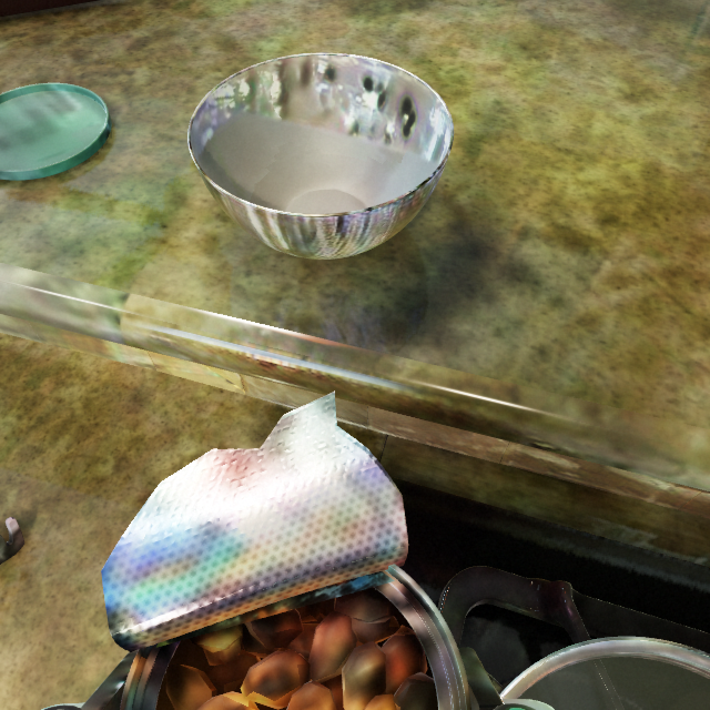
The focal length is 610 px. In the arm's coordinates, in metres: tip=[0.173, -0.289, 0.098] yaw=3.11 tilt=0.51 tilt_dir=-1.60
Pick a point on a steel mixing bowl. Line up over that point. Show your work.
Steel mixing bowl: at (369, 173)
Going straight down, the gripper lands at: (311, 674)
Error right in the image ≈ 0.021 m
Error up in the image ≈ 0.246 m
Image right, in the arm's axes = (cos(yaw), sin(yaw)) = (cos(3.11), sin(3.11)) = (-1.000, 0.032)
Image up, in the arm's axes = (-sin(yaw), cos(yaw)) = (-0.032, -1.000)
Move = error right × image right + error up × image up = 0.021 × (-1.000, 0.032) + 0.246 × (-0.032, -1.000) = (-0.029, -0.245) m
Goal = tip + move = (0.173, -0.289) + (-0.029, -0.245) = (0.144, -0.534) m
Distance to move = √((-0.029)² + (-0.245)²) = 0.247 m
Lined up before the move (within 0.02 m)? 0.247 ≥ 0.02, so no
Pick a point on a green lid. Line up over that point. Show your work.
Green lid: at (77, 120)
Going straight down, the gripper lands at: (311, 674)
Error right in the image ≈ -0.156 m
Error up in the image ≈ 0.302 m
Image right, in the arm's axes = (cos(yaw), sin(yaw)) = (cos(3.11), sin(3.11)) = (-1.000, 0.032)
Image up, in the arm's axes = (-sin(yaw), cos(yaw)) = (-0.032, -1.000)
Move = error right × image right + error up × image up = -0.156 × (-1.000, 0.032) + 0.302 × (-0.032, -1.000) = (0.146, -0.307) m
Goal = tip + move = (0.173, -0.289) + (0.146, -0.307) = (0.319, -0.596) m
Distance to move = √(0.146² + (-0.307)²) = 0.340 m
Lined up before the move (within 0.02 m)? 0.340 ≥ 0.02, so no
